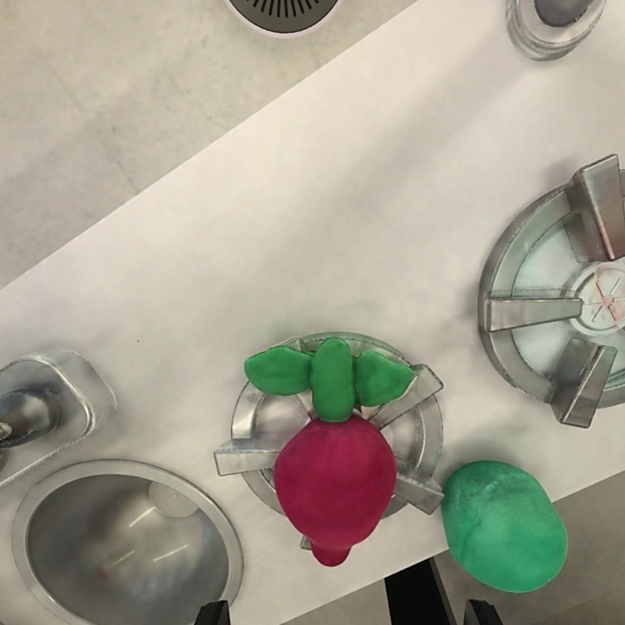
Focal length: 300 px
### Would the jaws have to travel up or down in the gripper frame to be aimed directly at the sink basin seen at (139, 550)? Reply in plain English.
In gripper coordinates, pointing straight at the sink basin seen at (139, 550) requires the gripper to move down.

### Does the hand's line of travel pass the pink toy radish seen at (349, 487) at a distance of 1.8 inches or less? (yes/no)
Yes

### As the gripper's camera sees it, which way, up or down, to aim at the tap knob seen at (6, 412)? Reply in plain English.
To point right at the tap knob seen at (6, 412), the image-frame shift for the gripper is up.

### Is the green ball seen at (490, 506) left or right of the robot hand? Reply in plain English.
Compared with the jaws, the green ball seen at (490, 506) is off to the right.

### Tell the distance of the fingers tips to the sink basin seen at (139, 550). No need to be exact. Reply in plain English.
Straight-line range from the fingertips to the sink basin seen at (139, 550): 10 inches.

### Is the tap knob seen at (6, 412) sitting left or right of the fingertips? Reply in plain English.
To line up with the tap knob seen at (6, 412), the gripper must shift left.

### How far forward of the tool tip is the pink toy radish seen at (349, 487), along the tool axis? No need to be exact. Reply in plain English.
In the pointing direction, the distance still to close between the jaws and the pink toy radish seen at (349, 487) is 1 inch.

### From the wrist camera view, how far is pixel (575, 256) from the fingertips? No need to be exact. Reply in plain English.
From the fingertips, the distance to pixel (575, 256) comes to 8 inches.

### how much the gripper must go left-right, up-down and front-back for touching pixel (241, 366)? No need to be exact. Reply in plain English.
To touch pixel (241, 366), the robot must shift its gripper 2 inches left, 2 inches up and 4 inches forward.

